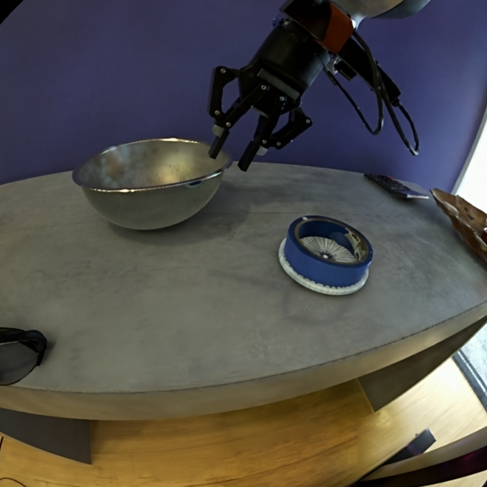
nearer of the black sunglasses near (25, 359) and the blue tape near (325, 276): the black sunglasses
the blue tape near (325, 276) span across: 8.6cm
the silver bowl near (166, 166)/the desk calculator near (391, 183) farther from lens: the desk calculator
